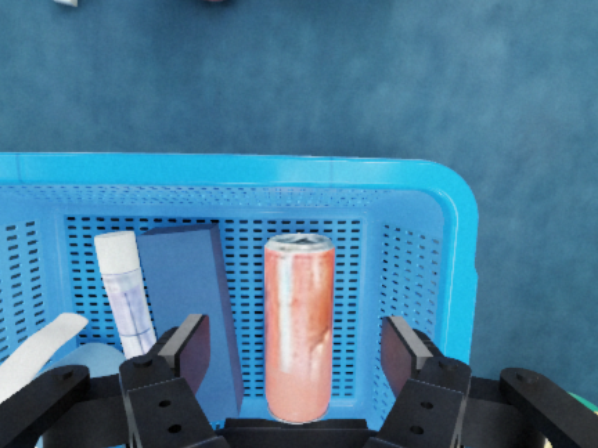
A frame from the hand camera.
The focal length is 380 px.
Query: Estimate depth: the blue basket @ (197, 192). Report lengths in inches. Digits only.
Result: 10.0
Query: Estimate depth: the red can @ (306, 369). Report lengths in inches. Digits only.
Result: 11.2
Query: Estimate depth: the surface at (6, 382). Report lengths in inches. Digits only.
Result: 8.7
